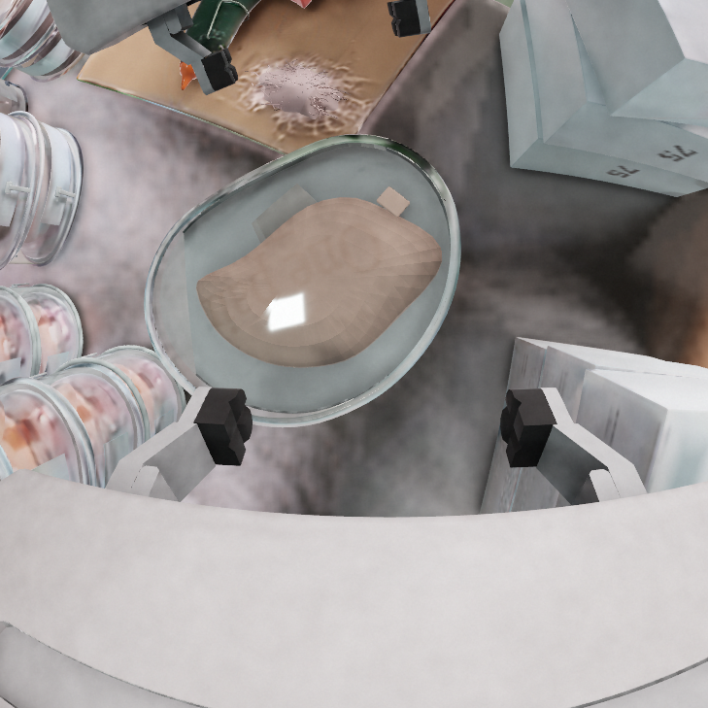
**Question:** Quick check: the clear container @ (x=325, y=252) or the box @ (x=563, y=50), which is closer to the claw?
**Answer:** The clear container

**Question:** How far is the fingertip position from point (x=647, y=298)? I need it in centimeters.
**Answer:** 30.1 cm

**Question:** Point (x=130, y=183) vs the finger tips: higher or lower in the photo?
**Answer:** Higher

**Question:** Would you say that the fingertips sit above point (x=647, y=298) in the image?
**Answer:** No

